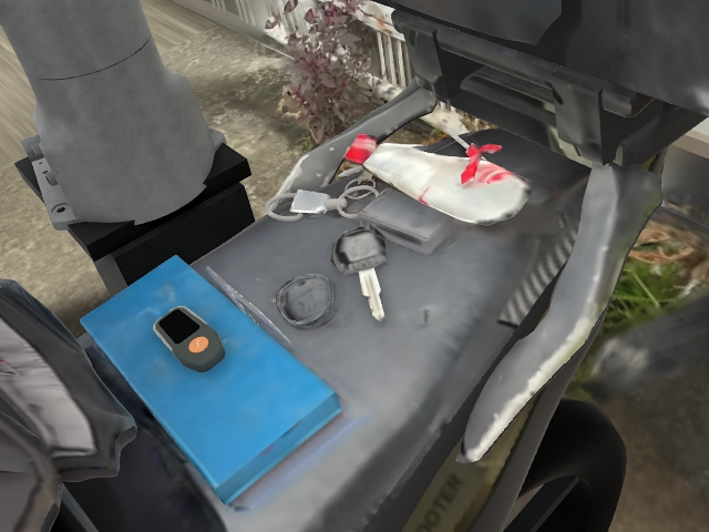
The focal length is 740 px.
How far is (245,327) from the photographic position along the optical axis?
0.459 metres

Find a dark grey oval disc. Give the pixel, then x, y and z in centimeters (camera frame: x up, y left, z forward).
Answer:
(293,303), at (-2.5, 4.1, 48.9)

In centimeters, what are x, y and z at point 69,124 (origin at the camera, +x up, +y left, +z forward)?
(11.8, 23.9, 61.7)

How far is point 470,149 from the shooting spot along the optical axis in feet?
1.603

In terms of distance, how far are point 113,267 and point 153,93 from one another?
6.70 inches

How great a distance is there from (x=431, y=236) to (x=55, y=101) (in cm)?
34.0

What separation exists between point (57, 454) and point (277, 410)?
13.1 cm

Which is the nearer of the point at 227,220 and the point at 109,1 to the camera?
the point at 109,1

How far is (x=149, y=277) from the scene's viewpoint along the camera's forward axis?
51.4 cm

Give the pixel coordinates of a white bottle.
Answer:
(475, 177)

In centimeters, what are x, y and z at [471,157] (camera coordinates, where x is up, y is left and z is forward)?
(7.1, -7.6, 48.1)

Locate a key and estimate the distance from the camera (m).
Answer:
(365, 246), 0.499 m

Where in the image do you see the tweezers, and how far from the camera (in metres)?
(228, 290), 0.502 metres

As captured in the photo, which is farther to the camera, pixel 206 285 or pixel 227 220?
pixel 227 220

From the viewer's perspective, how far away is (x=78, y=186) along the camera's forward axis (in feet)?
2.136

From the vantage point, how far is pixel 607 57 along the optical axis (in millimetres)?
385

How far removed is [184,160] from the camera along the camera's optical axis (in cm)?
67.2

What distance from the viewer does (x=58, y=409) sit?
341mm

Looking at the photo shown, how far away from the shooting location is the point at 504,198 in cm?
47.4

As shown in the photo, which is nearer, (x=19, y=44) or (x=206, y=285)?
(x=206, y=285)

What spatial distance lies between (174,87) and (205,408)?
0.353 meters

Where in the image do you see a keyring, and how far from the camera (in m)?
(322, 203), 0.544 m
